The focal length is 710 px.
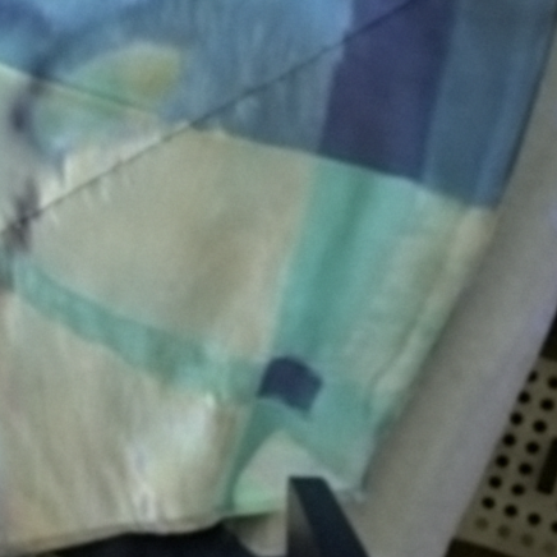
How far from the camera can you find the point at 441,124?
6.97 inches

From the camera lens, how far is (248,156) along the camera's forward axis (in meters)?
0.187

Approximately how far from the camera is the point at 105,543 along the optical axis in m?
0.240

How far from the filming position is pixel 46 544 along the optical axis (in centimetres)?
21.6

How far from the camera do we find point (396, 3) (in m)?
0.176

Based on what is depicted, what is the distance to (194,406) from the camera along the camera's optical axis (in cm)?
19.8

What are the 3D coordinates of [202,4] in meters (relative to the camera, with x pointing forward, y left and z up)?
(0.188, 0.021, 0.073)

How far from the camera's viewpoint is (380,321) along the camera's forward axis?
185mm

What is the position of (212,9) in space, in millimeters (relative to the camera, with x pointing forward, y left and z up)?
(188, 18, 71)

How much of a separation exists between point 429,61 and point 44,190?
0.358ft

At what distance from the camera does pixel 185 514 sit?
20.0cm

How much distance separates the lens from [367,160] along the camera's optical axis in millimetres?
182

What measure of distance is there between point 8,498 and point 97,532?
0.031 metres

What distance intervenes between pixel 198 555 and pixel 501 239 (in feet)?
0.469

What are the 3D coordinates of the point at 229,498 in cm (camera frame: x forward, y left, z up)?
(20.0, 1.5, -6.3)
